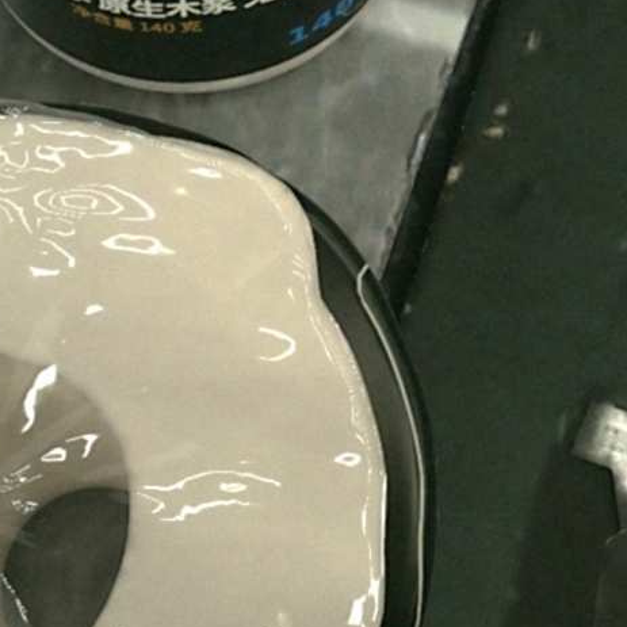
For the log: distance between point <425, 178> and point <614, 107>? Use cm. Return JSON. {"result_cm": 4.4}
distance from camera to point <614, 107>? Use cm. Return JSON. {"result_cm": 25.9}
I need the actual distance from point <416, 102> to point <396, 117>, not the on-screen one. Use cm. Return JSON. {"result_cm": 0.6}
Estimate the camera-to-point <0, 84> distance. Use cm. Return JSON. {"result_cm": 25.7}
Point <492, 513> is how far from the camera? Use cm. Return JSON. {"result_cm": 23.2}
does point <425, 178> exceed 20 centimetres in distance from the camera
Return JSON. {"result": true}
